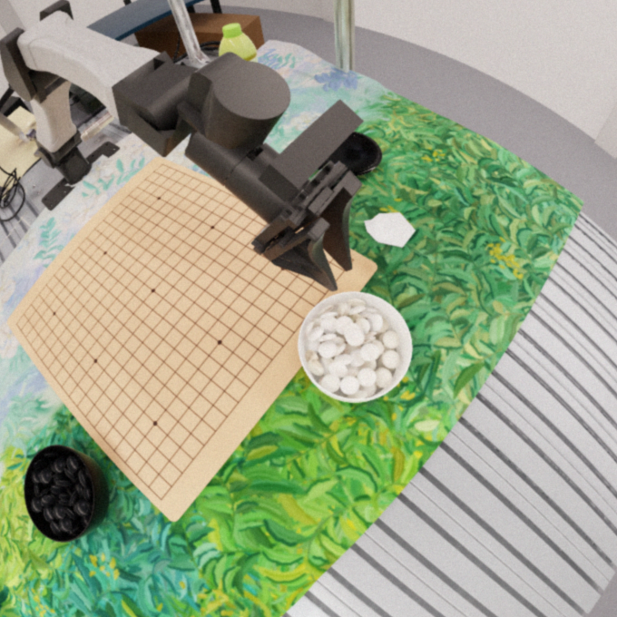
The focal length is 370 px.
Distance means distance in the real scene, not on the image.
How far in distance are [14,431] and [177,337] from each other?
1.077 ft

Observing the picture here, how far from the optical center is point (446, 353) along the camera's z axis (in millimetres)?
447

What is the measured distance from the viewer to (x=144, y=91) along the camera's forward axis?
0.26m

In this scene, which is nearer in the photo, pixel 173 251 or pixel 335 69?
pixel 173 251

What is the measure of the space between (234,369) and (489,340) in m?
0.34

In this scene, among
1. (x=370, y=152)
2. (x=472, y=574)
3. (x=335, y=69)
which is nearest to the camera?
(x=472, y=574)

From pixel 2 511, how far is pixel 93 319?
35.7cm

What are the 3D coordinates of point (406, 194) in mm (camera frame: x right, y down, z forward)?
(159, -188, 565)

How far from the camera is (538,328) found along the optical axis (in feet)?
1.50

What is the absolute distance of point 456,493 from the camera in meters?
0.37

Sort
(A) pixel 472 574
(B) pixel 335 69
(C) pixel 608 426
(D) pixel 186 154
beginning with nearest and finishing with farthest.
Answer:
(D) pixel 186 154, (A) pixel 472 574, (C) pixel 608 426, (B) pixel 335 69

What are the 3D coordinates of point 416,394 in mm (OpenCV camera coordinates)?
(133, 102, 426)

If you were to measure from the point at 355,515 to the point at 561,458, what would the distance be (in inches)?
11.38

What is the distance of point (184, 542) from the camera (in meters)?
0.36

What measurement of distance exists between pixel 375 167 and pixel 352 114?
1.129 feet

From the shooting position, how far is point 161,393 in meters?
0.44

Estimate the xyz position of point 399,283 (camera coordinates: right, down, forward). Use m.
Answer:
(0.125, -0.036, 0.493)

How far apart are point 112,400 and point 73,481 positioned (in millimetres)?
127

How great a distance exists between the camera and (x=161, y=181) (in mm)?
614

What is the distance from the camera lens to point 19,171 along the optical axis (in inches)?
32.45

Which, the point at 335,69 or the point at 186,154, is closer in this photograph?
the point at 186,154

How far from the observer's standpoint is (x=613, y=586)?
0.76m

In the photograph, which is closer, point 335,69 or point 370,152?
point 370,152
